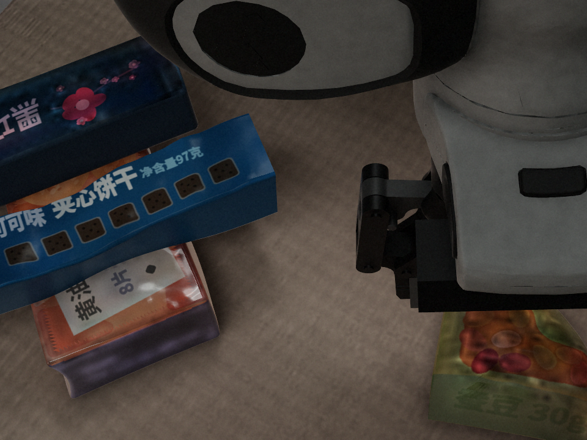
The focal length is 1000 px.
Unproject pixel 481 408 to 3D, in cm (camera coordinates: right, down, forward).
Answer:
(9.9, 10.0, 53.2)

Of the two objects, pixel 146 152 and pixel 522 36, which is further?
pixel 146 152

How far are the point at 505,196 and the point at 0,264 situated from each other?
30.4 cm

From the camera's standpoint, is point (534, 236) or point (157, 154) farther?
point (157, 154)

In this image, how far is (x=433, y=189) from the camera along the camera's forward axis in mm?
428

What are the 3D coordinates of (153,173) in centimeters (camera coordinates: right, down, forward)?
(-7.7, -2.5, 55.1)

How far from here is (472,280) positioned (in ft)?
1.09

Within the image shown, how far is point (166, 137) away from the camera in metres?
0.60

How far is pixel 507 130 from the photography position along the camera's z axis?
333 mm

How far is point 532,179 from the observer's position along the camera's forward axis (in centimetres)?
32.8

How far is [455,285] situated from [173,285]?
0.24 meters

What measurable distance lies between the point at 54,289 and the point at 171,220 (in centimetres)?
7.8

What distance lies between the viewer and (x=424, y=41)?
0.922 ft

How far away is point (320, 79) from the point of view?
0.30 m

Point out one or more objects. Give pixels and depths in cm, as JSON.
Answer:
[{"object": "blue snack package", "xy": [33, 255], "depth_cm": 53.5}, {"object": "dark blue box", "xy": [0, 159], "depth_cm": 56.7}, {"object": "orange snack box", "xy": [170, 302], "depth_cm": 55.1}]

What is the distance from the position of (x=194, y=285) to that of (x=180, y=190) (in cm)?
5.4

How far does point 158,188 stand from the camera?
1.791 ft

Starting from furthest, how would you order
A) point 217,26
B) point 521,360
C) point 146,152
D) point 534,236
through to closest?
point 146,152
point 521,360
point 534,236
point 217,26
